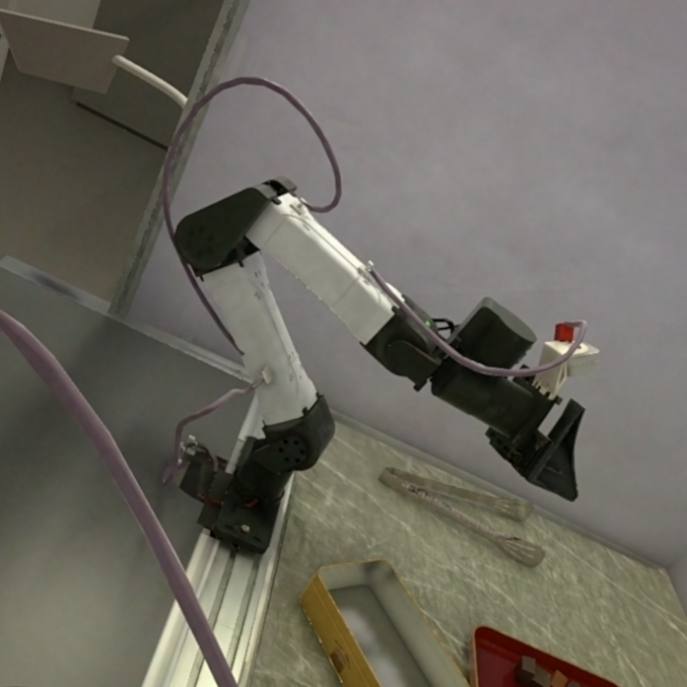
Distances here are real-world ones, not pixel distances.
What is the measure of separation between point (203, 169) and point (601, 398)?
28.10 inches

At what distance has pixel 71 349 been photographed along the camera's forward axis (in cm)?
105.3

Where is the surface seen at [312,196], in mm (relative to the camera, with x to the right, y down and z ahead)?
(-44, -214, 1079)

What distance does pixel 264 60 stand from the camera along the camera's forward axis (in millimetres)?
1002

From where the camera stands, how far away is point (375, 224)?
109.0 cm

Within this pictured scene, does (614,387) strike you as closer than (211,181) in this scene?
No

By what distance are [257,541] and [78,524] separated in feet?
0.668

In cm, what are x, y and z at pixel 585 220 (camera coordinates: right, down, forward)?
(34.7, -17.6, 105.9)

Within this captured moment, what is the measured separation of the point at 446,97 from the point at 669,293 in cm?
44.1

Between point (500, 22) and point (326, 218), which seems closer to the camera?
point (500, 22)

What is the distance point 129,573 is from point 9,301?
503 mm

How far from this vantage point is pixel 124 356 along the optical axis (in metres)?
1.097

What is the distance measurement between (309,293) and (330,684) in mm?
574

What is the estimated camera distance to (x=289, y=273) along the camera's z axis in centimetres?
113.6

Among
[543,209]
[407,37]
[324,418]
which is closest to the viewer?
[324,418]

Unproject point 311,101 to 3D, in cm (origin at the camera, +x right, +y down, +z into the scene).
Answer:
(-4.3, -33.3, 102.0)

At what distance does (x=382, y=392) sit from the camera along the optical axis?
1.222 meters

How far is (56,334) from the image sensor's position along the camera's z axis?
1.067m

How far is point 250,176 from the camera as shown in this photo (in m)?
1.074

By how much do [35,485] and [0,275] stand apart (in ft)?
1.440

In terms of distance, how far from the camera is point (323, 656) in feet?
2.651

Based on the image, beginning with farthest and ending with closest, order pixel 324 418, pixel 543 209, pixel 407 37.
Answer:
pixel 543 209, pixel 407 37, pixel 324 418

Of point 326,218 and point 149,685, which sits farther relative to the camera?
point 326,218
